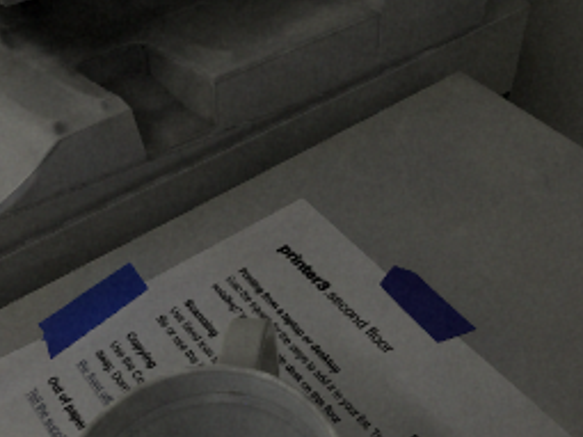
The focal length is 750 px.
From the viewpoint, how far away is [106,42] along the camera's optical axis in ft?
1.74

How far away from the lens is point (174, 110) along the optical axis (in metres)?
0.49

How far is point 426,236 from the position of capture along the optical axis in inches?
17.44

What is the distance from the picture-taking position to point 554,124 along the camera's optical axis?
2.497 feet

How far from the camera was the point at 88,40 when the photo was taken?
1.779 feet

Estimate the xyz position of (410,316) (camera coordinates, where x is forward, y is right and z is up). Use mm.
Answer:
(401, 66, -54)

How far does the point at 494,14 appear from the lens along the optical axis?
1.939 feet

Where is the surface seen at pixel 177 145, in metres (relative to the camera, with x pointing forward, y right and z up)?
(0.460, -0.067, 0.043)

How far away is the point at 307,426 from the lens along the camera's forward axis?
9.65 inches

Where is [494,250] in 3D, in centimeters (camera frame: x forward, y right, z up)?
(43.3, 12.1, -1.9)

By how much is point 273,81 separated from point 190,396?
26.6 centimetres

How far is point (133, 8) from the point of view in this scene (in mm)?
580

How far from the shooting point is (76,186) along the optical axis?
1.412 ft
